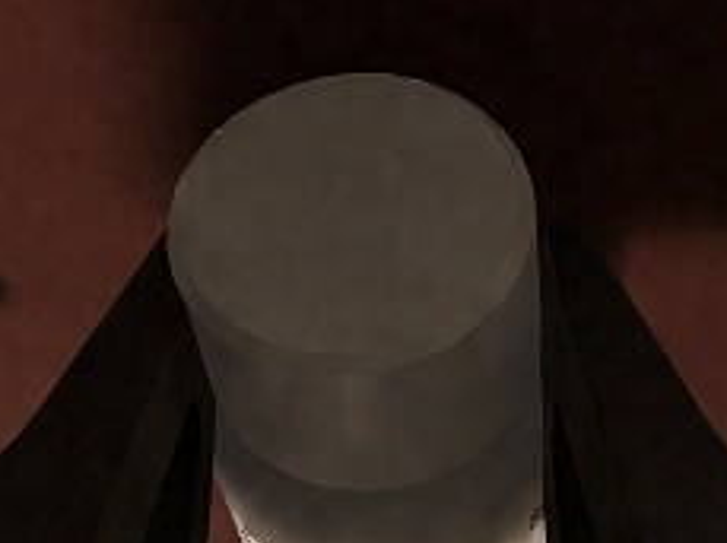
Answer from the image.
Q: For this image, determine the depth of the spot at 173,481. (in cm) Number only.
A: 12.4
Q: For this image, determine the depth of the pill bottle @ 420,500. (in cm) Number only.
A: 12.8
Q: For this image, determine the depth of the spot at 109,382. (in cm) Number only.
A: 10.5
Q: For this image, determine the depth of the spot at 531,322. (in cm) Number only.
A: 12.3
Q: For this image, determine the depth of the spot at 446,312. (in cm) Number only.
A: 11.1
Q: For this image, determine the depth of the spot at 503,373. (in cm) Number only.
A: 12.0
